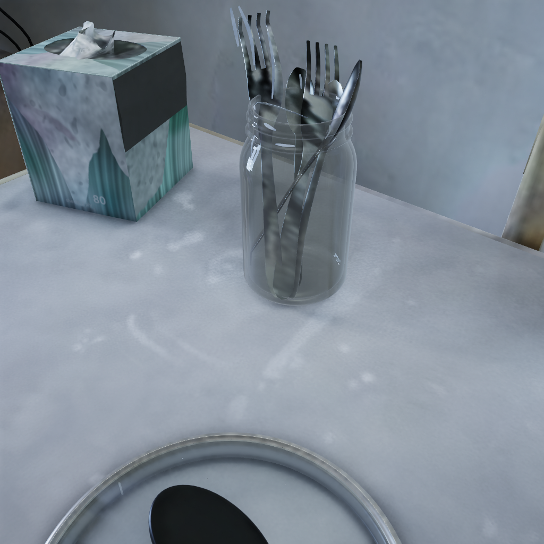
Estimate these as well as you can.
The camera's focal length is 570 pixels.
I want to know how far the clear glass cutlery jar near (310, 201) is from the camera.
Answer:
35.5 cm
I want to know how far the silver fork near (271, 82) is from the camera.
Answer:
36.7 cm
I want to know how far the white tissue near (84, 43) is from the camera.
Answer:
46.6 cm
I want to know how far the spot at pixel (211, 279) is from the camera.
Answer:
43.8 cm
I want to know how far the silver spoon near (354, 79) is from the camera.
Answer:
34.2 cm
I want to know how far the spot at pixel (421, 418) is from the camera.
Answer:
33.3 cm
